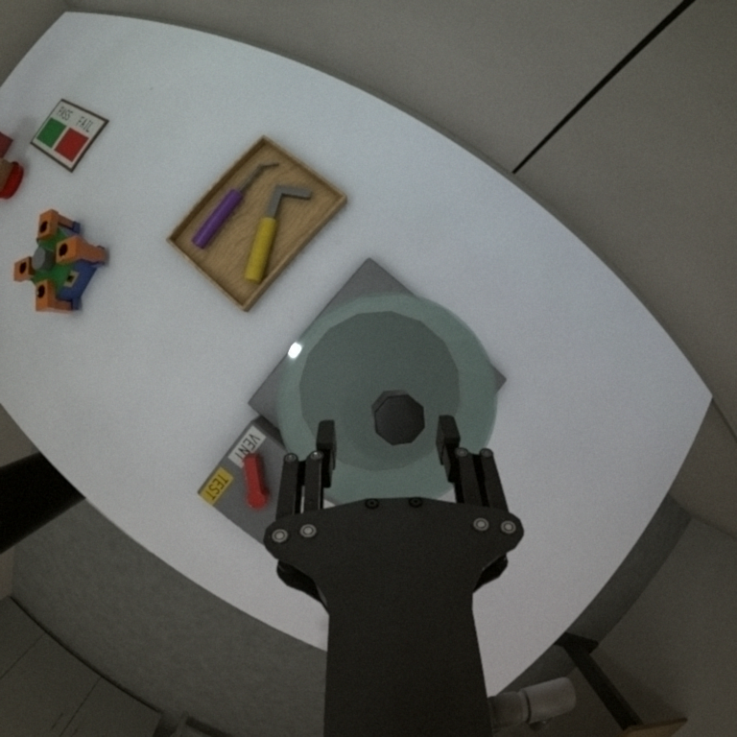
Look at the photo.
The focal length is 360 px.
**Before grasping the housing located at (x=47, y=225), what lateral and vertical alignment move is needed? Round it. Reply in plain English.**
37 cm to the left and 12 cm up.

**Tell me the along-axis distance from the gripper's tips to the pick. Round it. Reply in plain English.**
Approximately 21 cm.

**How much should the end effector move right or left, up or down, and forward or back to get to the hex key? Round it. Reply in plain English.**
The fingertips need to go 12 cm to the left, 3 cm up and 18 cm forward.

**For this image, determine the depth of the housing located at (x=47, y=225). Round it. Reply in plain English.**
I'd say 27 cm.

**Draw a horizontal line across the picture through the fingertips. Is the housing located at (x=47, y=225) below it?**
No.

